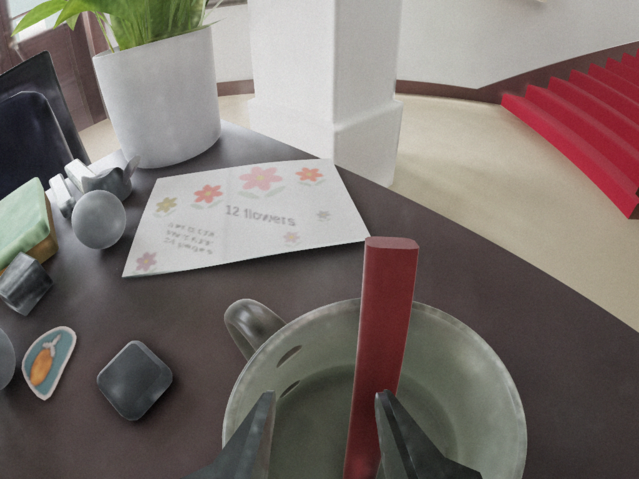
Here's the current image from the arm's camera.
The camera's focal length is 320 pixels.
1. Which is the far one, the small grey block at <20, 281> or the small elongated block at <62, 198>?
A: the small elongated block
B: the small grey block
A: the small elongated block
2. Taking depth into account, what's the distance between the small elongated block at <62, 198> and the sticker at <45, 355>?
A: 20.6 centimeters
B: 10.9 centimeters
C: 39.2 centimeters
A: 20.6 centimeters
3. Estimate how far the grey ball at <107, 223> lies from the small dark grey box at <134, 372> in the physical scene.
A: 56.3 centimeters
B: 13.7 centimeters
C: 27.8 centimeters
B: 13.7 centimeters
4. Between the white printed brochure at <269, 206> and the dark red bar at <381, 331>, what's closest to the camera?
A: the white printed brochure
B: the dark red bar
B: the dark red bar
